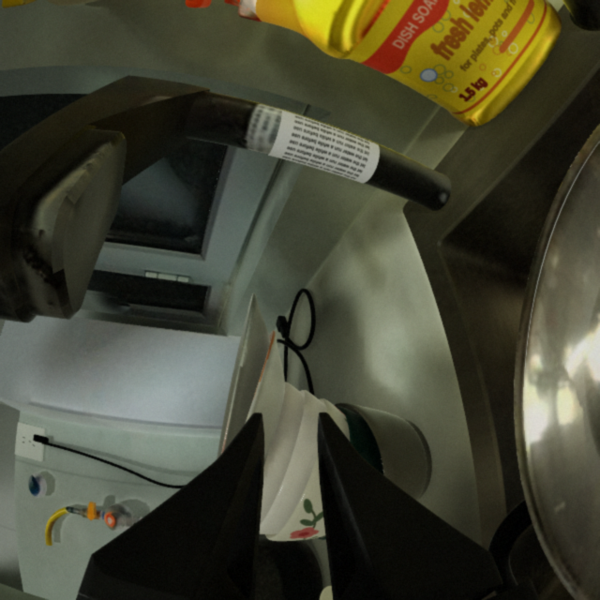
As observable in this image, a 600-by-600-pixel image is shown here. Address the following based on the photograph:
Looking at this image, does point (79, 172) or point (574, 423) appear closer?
point (79, 172)

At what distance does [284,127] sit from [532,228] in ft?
0.840

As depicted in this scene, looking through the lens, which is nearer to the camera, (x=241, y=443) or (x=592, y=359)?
(x=241, y=443)

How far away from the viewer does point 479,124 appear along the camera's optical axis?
0.652ft

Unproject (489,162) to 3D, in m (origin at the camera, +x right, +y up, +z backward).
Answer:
(0.156, 0.113, -0.197)

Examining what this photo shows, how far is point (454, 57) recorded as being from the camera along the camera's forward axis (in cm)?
14.0

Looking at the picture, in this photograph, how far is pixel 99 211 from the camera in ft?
0.243

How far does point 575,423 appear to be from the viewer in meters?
0.151

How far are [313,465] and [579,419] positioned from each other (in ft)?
0.718

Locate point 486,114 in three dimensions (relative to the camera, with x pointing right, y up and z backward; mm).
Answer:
(154, 153, -184)

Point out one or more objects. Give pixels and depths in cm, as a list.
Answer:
- black power cord (311, 331): 47.4 cm

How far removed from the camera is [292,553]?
33.6 cm

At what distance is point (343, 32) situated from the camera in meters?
0.132

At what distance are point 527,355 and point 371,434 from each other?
0.126 m

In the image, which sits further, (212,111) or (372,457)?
(372,457)

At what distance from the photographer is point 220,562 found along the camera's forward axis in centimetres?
3.8

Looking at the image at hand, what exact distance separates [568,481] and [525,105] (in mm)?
278

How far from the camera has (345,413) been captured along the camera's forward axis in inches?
8.79
